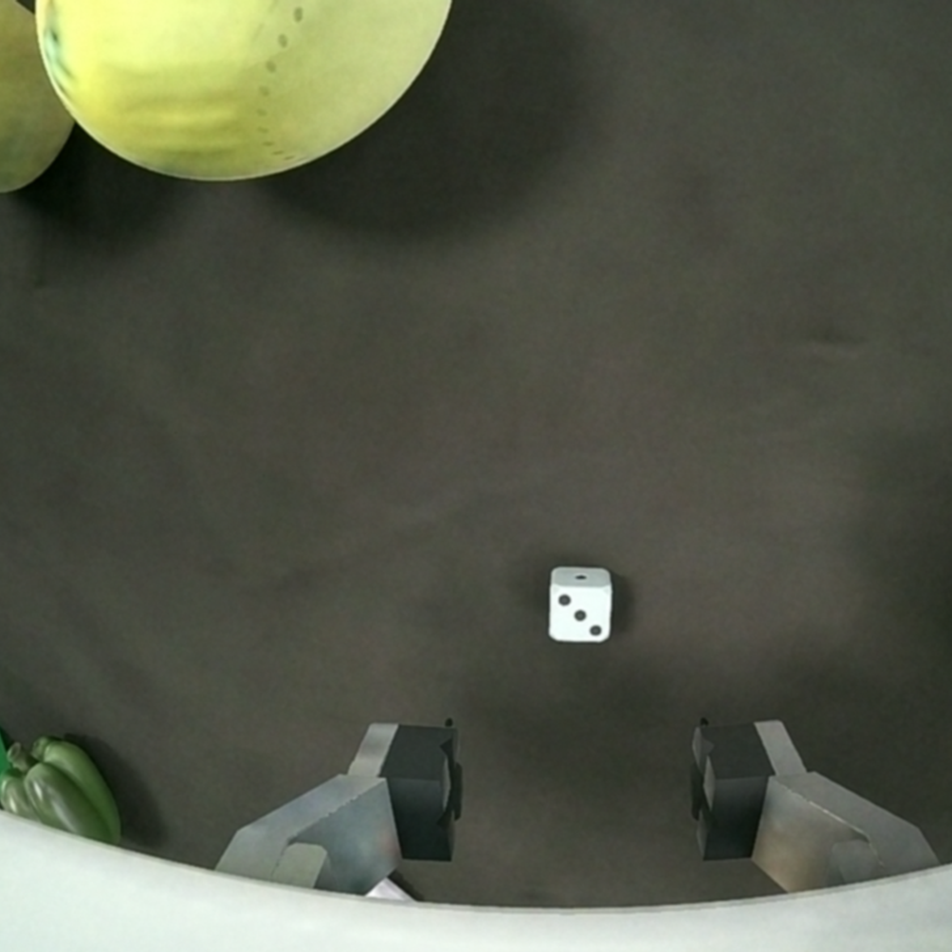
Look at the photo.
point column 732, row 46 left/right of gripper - Right.
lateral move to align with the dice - 0.1 in right.
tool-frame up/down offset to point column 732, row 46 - 6.0 in up.
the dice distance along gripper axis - 2.4 in.
